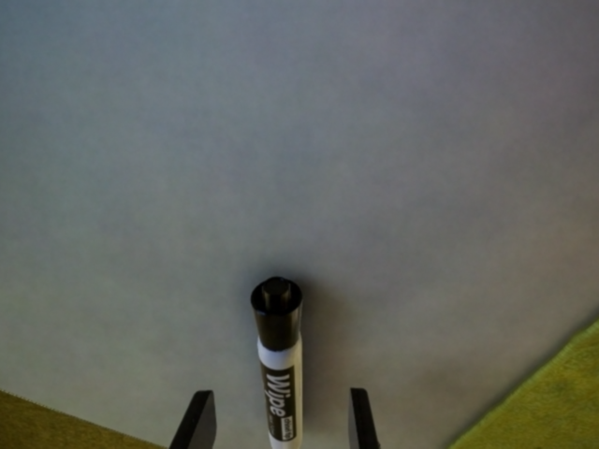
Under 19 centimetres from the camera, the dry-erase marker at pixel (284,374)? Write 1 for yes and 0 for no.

1

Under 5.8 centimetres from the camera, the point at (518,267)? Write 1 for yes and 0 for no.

0

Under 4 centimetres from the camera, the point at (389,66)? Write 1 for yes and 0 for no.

0

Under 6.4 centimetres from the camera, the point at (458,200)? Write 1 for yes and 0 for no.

0

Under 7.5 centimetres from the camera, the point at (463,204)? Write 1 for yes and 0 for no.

0

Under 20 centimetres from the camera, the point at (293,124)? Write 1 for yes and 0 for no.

1

